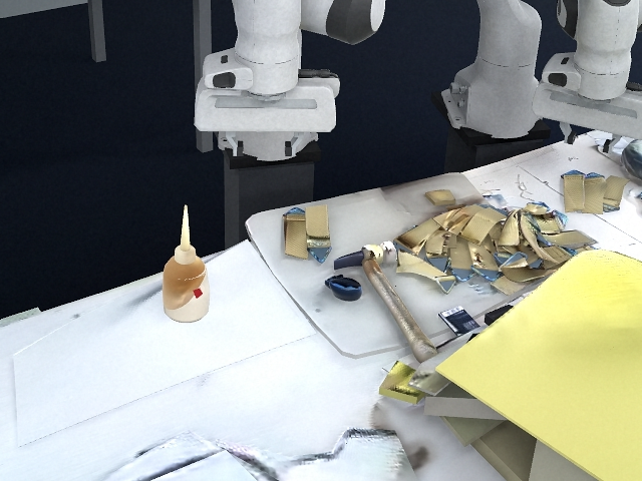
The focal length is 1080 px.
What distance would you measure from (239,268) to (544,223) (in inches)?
20.24

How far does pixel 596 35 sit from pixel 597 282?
0.420m

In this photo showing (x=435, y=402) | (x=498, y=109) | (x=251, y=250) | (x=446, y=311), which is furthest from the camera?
(x=498, y=109)

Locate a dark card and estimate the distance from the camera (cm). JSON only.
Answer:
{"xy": [454, 321], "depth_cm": 156.0}

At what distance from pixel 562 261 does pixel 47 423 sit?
81.4 cm

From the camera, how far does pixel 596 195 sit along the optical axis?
6.165 feet

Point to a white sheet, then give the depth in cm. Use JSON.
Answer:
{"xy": [114, 336], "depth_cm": 150.9}

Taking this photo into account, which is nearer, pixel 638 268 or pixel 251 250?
pixel 638 268

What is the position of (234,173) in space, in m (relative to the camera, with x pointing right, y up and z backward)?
(-0.160, 0.123, -1.986)

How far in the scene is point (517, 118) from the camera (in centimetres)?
204.6

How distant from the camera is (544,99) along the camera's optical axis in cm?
177.0

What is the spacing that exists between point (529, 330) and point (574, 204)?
1.897ft

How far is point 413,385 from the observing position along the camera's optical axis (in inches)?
52.63

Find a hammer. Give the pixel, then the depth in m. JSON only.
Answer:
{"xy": [410, 331], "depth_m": 1.506}

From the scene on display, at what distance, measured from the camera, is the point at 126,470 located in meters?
1.285

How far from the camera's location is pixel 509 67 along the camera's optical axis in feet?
6.537

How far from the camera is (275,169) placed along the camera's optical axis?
76.93 inches

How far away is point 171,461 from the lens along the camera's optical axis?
129.9 centimetres

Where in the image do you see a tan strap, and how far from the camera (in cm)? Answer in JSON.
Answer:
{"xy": [439, 251], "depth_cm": 169.0}

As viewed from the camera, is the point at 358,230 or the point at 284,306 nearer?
the point at 284,306

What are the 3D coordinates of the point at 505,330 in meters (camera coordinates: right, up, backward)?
(0.229, -0.112, -1.344)
